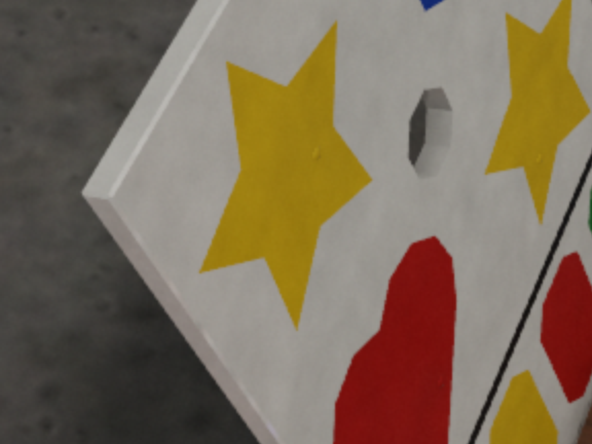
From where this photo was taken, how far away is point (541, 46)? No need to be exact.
About 8 inches
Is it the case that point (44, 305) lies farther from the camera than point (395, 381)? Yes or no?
Yes
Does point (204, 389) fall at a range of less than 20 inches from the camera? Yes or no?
Yes
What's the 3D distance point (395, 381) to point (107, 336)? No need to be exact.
About 3 inches
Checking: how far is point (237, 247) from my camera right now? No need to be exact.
About 6 inches
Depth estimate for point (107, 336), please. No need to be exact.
About 10 inches
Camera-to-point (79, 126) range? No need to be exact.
About 10 inches
